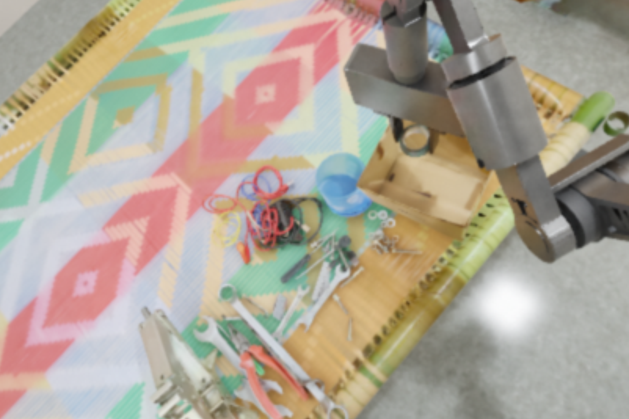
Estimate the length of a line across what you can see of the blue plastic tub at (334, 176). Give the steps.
Real size: about 11.0 cm
Edges: (337, 153), (346, 213)
Size in the image = sqrt((346 - 337)^2 + (213 - 153)^2) = 61 px
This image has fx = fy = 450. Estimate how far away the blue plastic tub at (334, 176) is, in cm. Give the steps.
Depth = focal length * real size / size in the image = 450 * 11.0 / 61 = 81.1 cm
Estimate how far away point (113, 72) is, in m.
1.155
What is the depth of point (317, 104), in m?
0.964
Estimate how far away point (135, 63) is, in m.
1.147
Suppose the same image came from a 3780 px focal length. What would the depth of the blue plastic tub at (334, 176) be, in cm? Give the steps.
Depth = focal length * real size / size in the image = 3780 * 11.0 / 61 = 681.6 cm
